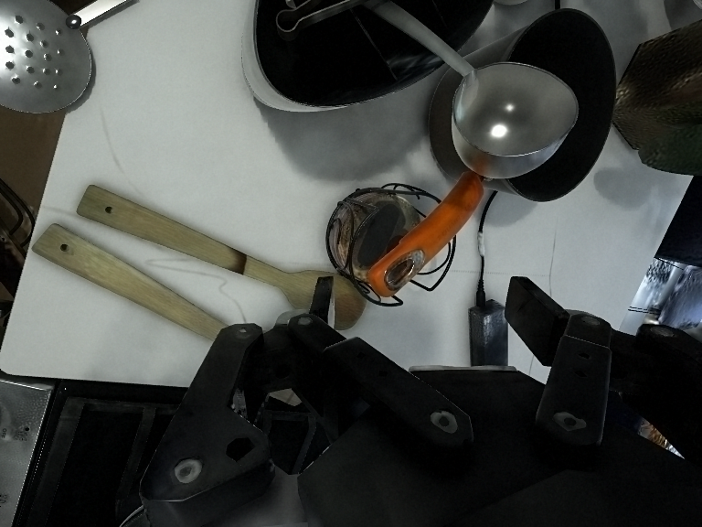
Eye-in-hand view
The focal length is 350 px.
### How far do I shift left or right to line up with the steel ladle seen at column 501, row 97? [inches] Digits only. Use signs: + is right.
2.6

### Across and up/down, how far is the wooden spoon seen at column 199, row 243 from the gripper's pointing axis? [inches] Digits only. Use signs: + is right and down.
(-6.9, 1.3)

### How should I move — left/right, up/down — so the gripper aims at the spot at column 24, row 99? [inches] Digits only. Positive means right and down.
(-10.8, -3.6)

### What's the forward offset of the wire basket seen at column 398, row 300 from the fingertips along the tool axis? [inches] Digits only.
6.6

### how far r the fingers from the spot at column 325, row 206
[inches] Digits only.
9.2

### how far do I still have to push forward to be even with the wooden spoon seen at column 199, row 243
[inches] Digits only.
6.5

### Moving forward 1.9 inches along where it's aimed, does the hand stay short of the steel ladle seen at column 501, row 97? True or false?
true

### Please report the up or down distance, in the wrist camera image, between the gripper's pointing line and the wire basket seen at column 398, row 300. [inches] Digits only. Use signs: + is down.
3.8

